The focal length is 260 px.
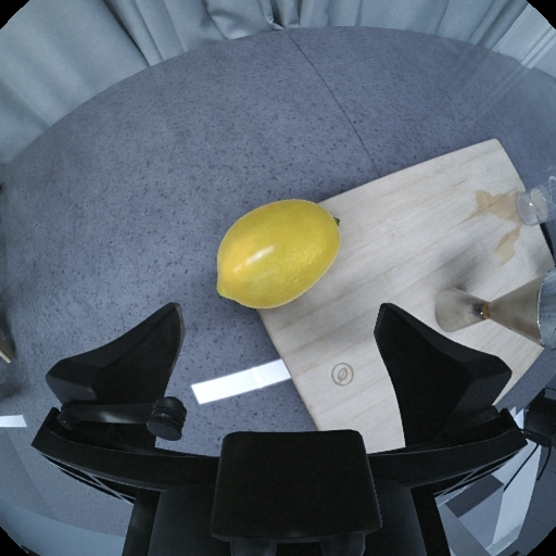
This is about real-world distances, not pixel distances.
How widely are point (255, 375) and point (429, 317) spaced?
6.33 inches

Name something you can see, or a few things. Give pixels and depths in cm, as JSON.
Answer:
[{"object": "silver double jigger", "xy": [514, 308], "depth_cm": 10.8}, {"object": "yellow lemon", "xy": [303, 235], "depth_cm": 14.2}]

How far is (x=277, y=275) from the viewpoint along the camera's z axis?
14.4 centimetres

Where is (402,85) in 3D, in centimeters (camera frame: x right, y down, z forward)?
(16.4, -25.4, 24.4)

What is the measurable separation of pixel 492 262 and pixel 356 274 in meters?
0.16

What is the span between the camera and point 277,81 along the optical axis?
0.24m

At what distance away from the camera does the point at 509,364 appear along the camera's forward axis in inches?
7.54

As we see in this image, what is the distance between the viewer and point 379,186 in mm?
208

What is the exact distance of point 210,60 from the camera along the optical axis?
24.6cm

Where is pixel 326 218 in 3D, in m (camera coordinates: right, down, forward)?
(0.029, -0.036, 0.150)

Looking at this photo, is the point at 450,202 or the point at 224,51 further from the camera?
the point at 224,51

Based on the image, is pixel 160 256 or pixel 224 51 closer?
pixel 160 256

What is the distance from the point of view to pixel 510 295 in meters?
0.12

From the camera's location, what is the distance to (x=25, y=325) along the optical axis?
0.696ft

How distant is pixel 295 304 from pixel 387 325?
0.09 m

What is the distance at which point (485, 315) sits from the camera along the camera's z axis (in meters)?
0.14

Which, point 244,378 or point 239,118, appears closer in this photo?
point 244,378

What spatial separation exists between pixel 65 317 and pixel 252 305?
227mm
